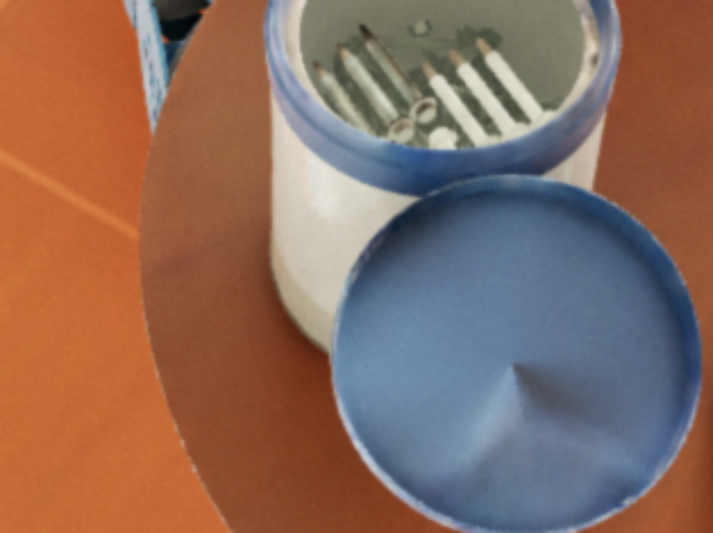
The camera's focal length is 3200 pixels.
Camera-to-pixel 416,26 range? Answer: Approximately 1.32m.
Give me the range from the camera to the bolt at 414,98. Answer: Approximately 1.29m.
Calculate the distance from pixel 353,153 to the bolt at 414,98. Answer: Approximately 0.10m.
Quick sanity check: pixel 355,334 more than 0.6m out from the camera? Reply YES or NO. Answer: YES.
